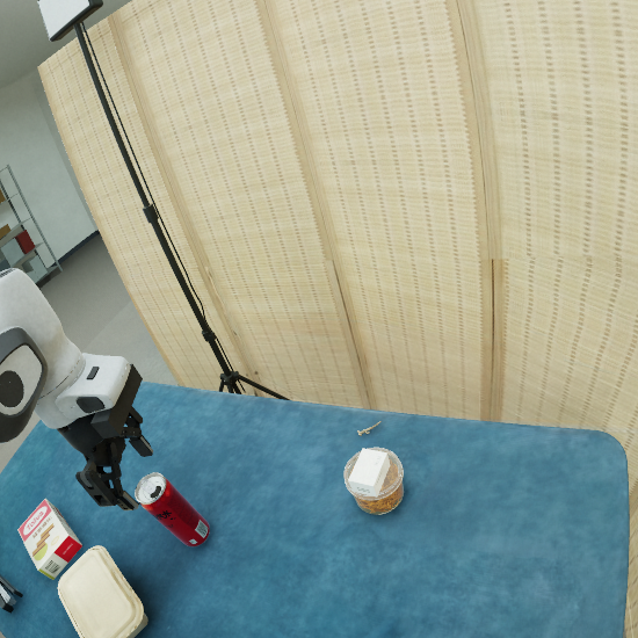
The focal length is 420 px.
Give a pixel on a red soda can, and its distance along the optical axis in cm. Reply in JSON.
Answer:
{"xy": [159, 505], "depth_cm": 51.3}

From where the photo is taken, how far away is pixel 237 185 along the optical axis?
1233 millimetres

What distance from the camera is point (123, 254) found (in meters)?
1.586

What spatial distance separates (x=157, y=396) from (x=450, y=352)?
824 mm

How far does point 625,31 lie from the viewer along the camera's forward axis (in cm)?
40.9

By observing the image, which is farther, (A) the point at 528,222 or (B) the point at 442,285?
(B) the point at 442,285

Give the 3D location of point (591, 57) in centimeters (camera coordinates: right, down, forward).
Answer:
(42.6, -44.5, 48.3)

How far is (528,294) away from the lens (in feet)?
2.858

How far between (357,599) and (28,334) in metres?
0.508

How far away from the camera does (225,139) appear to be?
1144 millimetres

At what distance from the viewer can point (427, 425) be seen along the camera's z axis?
2.220 feet

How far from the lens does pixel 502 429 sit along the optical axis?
62.3 centimetres

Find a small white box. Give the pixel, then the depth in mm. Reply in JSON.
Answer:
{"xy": [364, 477], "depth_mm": 517}

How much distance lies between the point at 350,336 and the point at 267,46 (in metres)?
0.973

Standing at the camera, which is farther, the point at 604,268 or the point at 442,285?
the point at 442,285

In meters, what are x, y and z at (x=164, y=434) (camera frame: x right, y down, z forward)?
(-0.338, 0.242, 0.831)

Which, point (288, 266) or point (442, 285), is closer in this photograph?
point (442, 285)

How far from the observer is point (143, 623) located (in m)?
0.471

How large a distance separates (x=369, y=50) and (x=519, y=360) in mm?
842
